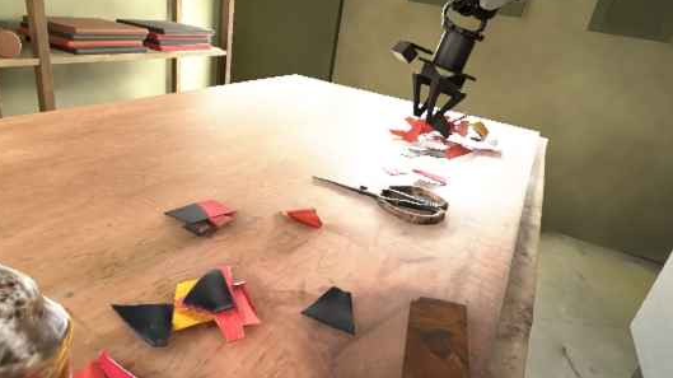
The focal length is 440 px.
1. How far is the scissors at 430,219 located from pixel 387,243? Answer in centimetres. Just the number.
10.3
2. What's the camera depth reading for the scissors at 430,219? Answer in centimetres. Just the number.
66.7
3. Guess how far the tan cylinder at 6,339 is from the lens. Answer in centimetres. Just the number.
22.3
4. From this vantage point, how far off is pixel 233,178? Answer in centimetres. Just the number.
71.8
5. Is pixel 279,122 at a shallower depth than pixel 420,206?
no
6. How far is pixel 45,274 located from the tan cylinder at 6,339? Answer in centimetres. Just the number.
23.3
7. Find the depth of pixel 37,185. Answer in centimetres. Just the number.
59.0
